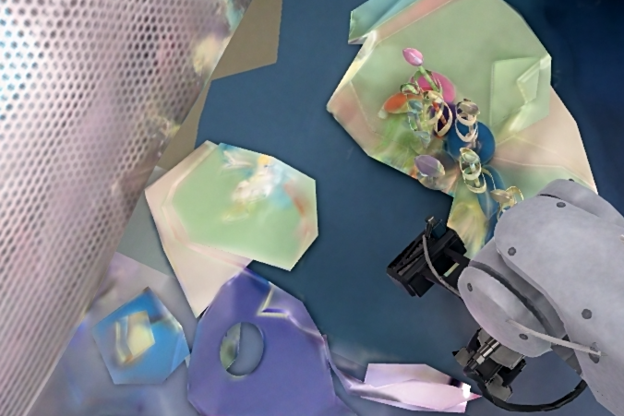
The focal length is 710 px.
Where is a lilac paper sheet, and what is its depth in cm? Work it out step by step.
Location: (397, 382)
Edges: (390, 404), (402, 364)
Size in the image = √((402 − 390)² + (404 − 364)²) = 42 px
Physical size ≈ 4.1 cm
Distance = focal length × physical size / size in the image = 710 × 4.1 / 42 = 69.3 cm
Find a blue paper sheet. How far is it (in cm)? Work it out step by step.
Location: (132, 348)
Edges: (108, 368), (175, 319)
Size in the image = √((175 − 108)² + (368 − 319)²) = 83 px
Physical size ≈ 9.2 cm
Distance = focal length × physical size / size in the image = 710 × 9.2 / 83 = 78.7 cm
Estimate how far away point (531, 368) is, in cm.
69.4
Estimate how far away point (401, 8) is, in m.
0.837
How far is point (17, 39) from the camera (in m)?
0.600
